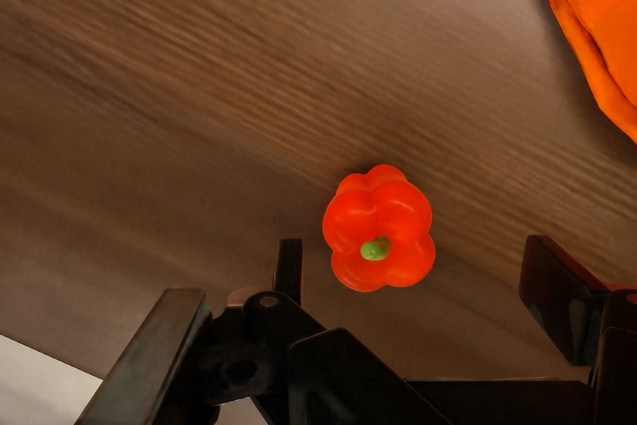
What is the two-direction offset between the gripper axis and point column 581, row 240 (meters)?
0.107 right; 0.033 down
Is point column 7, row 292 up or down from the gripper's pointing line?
down
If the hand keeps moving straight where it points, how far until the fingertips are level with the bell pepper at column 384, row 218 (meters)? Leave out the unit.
0.037
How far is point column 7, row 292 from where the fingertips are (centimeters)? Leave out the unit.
22.9
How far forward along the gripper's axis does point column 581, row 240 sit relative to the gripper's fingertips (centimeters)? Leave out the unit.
9.0
